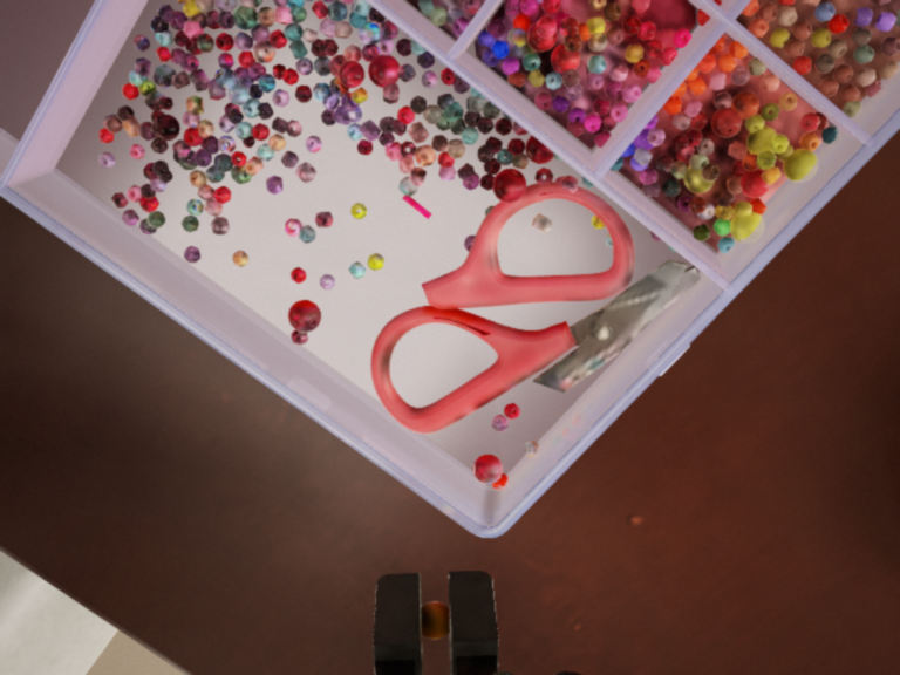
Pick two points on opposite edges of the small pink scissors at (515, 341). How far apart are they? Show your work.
True span ≈ 6.5 cm
Edge pixels: (373, 386), (693, 286)
Span in pixels = √((693 - 373)² + (386 - 286)²) = 335 px
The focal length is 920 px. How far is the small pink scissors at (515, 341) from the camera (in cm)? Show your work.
Depth = focal length × true span / span in pixels = 920 × 6.5 / 335 = 17.9 cm
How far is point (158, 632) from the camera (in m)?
0.223
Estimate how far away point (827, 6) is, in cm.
15.0
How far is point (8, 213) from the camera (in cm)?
18.6
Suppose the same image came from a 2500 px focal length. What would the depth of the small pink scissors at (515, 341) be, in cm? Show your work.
Depth = focal length × true span / span in pixels = 2500 × 6.5 / 335 = 48.5 cm
